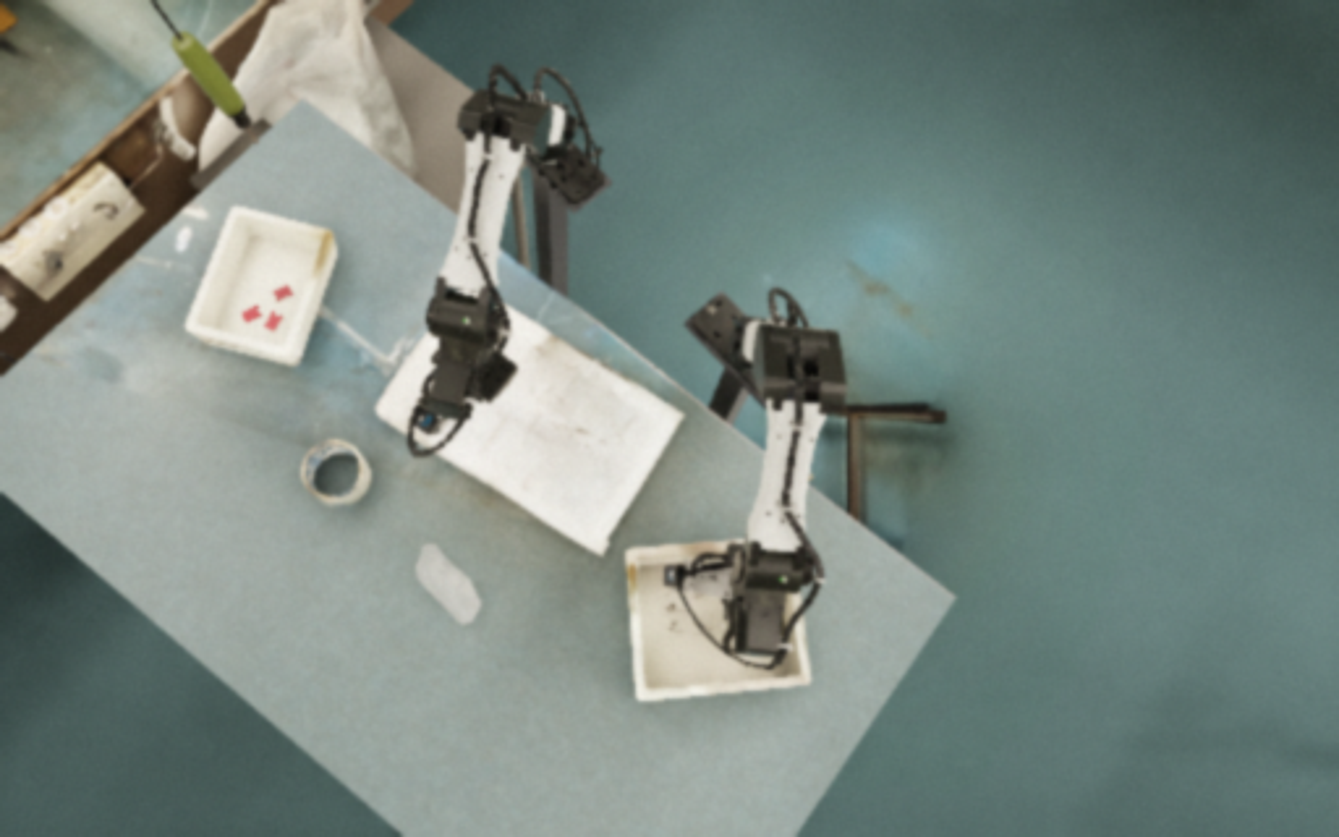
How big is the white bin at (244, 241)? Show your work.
True size ≈ 21.0 cm
Opposite edges: (239, 352), (286, 220)
Size in the image = √((286 - 239)² + (352 - 220)²) = 140 px
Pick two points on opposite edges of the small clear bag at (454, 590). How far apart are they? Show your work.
True size ≈ 10.8 cm
Opposite edges: (421, 557), (475, 611)
Size in the image = √((475 - 421)² + (611 - 557)²) = 76 px
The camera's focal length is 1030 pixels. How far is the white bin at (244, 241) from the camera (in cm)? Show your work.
Distance = focal length × true size / size in the image = 1030 × 21.0 / 140 = 154.5 cm
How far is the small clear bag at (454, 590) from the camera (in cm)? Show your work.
Distance = focal length × true size / size in the image = 1030 × 10.8 / 76 = 146.4 cm
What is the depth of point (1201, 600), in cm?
231.8
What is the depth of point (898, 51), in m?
2.664
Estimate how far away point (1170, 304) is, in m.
2.524
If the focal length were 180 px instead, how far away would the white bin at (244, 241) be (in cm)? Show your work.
Distance = focal length × true size / size in the image = 180 × 21.0 / 140 = 27.0 cm
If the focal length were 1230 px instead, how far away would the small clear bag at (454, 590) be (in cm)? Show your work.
Distance = focal length × true size / size in the image = 1230 × 10.8 / 76 = 174.8 cm
